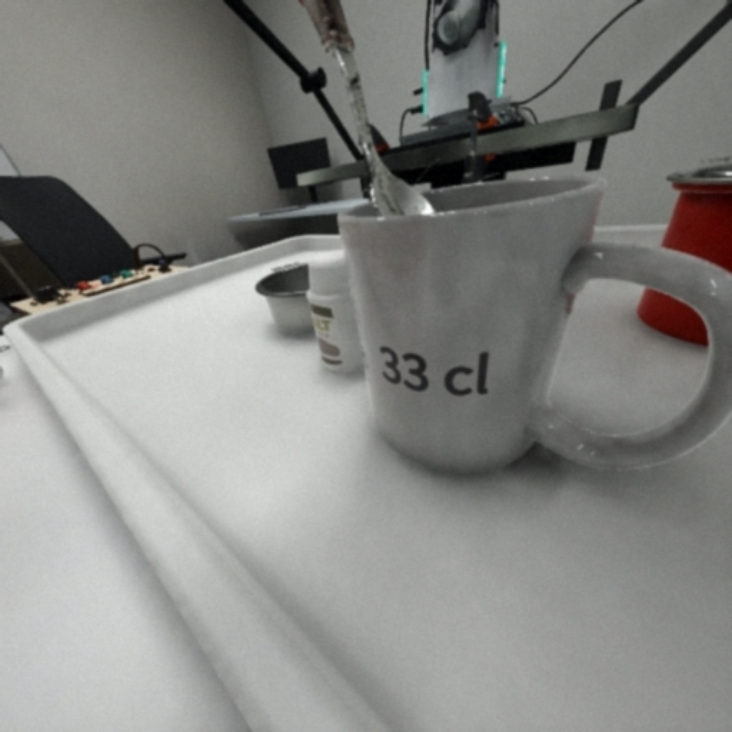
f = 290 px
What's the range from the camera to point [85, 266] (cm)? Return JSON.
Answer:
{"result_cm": 130.1}
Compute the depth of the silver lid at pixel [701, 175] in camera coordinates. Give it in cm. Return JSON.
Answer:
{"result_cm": 14.1}
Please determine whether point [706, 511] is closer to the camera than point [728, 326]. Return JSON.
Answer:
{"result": false}
